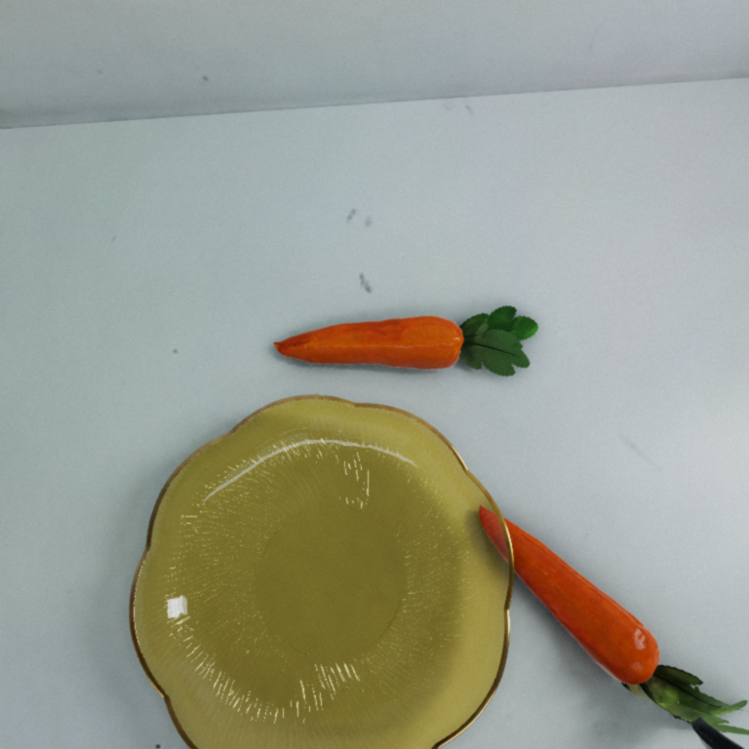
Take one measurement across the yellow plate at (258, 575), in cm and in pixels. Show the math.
True size ≈ 24.8 cm
Edges: (135, 571), (513, 571)
Apparent size = 513 - 135 = 378 px
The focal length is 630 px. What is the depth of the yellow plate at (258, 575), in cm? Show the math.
Distance = focal length * true size / apparent size = 630 * 24.8 / 378 = 41.3 cm
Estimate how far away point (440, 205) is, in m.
0.55
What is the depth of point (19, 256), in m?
0.53
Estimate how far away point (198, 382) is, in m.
0.49
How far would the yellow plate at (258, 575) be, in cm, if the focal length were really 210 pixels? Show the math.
Distance = focal length * true size / apparent size = 210 * 24.8 / 378 = 13.8 cm
